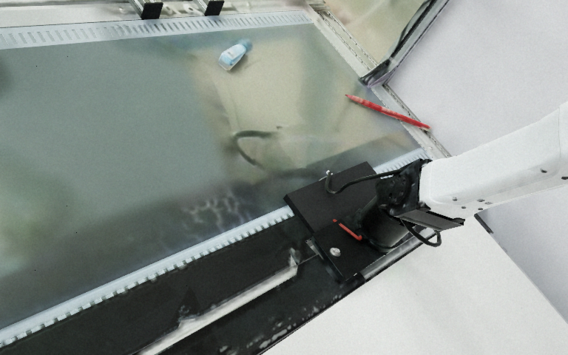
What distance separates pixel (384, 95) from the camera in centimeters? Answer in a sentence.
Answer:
The camera is separated from pixel (384, 95) by 93.7cm.
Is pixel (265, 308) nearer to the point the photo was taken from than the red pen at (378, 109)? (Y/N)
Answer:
Y
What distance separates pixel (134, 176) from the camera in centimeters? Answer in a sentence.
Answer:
Looking through the camera, pixel (134, 176) is about 57.9cm away.
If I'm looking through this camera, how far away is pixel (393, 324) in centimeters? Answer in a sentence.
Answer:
Measured from the camera, pixel (393, 324) is 61.8cm away.
